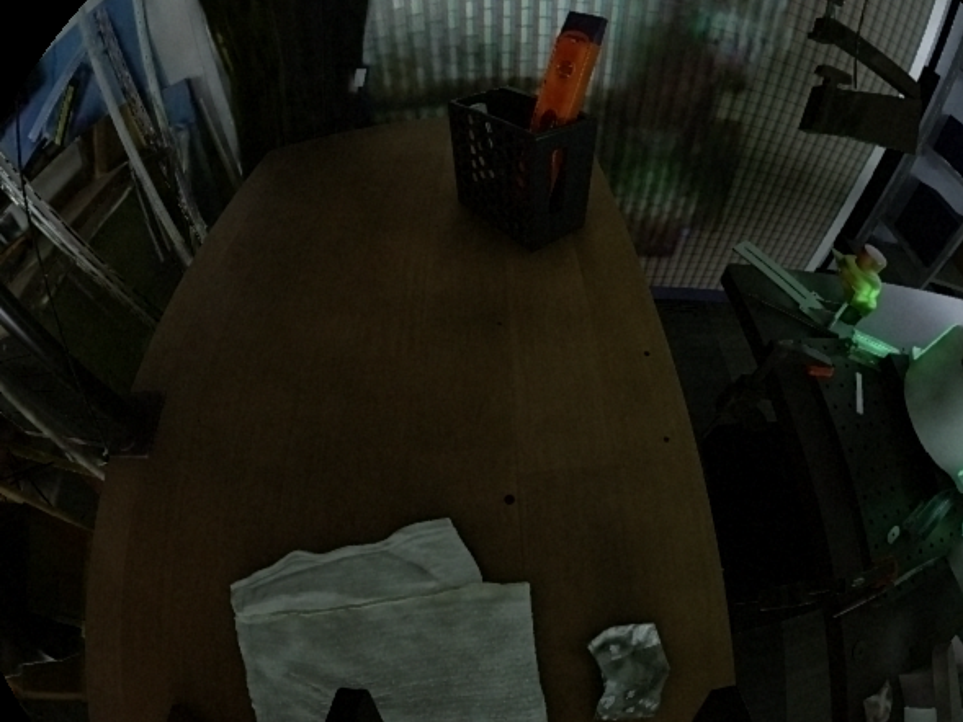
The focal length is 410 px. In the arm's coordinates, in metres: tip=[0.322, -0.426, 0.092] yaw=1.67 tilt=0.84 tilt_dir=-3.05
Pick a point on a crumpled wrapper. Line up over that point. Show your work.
Crumpled wrapper: at (620, 660)
Going straight down, the gripper lands at: (528, 638)
Error right in the picture: about 0.060 m
Error up in the picture: about -0.019 m
Picture right, in the arm's axes = (cos(yaw), sin(yaw)) = (cos(1.67), sin(1.67)) = (-0.099, 0.995)
Picture up, in the arm's axes = (-sin(yaw), cos(yaw)) = (-0.995, -0.099)
Move = error right * picture right + error up * picture up = 0.060 * (-0.099, 0.995) + (-0.019) * (-0.995, -0.099) = (0.013, 0.062) m
Goal = tip + move = (0.322, -0.426) + (0.013, 0.062) = (0.335, -0.364) m
Length of the move = sqrt(0.013^2 + 0.062^2) = 0.063 m
Lined up already (within 0.02 m)? 0.063 >= 0.02, so no
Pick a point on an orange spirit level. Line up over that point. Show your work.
Orange spirit level: at (566, 95)
Going straight down, the gripper lands at: (528, 638)
Error right in the picture: about 0.037 m
Error up in the picture: about 0.407 m
Picture right, in the arm's axes = (cos(yaw), sin(yaw)) = (cos(1.67), sin(1.67)) = (-0.099, 0.995)
Picture up, in the arm's axes = (-sin(yaw), cos(yaw)) = (-0.995, -0.099)
Move = error right * picture right + error up * picture up = 0.037 * (-0.099, 0.995) + 0.407 * (-0.995, -0.099) = (-0.409, -0.003) m
Goal = tip + move = (0.322, -0.426) + (-0.409, -0.003) = (-0.087, -0.429) m
Length of the move = sqrt((-0.409)^2 + (-0.003)^2) = 0.409 m
Lined up already (within 0.02 m)? 0.409 >= 0.02, so no
